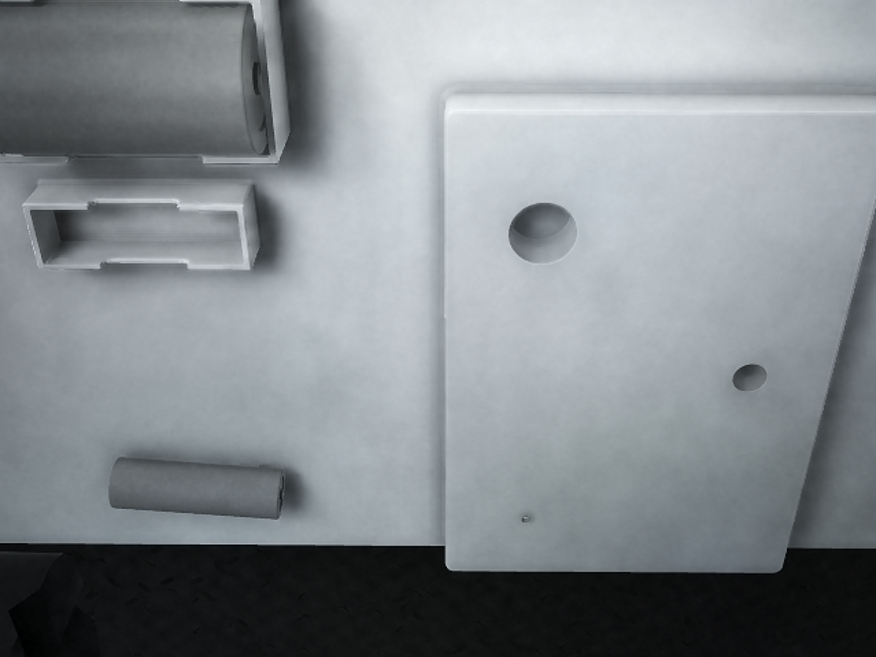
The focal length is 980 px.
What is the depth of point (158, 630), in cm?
35.5
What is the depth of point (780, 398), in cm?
27.0
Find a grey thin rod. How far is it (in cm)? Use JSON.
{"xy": [202, 486], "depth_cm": 29.0}
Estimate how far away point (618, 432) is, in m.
0.277
